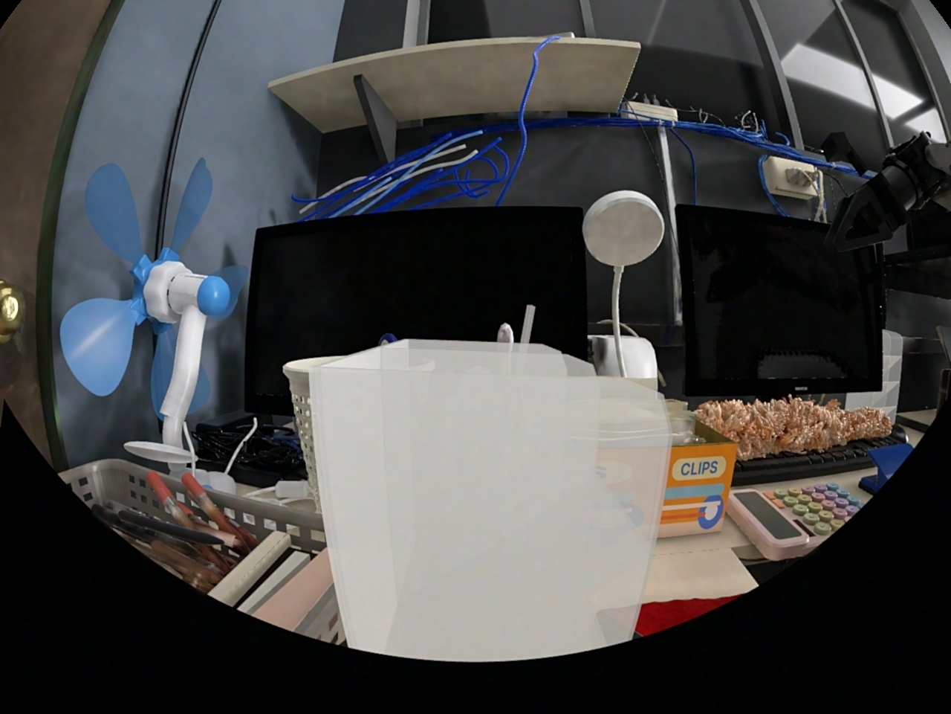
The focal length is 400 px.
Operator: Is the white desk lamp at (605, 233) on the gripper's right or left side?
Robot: Should be right.
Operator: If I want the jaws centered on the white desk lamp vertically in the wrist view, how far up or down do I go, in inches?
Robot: Around 7.4 inches up, I think.
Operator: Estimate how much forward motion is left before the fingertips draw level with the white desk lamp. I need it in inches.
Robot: The white desk lamp: 11.6 inches.
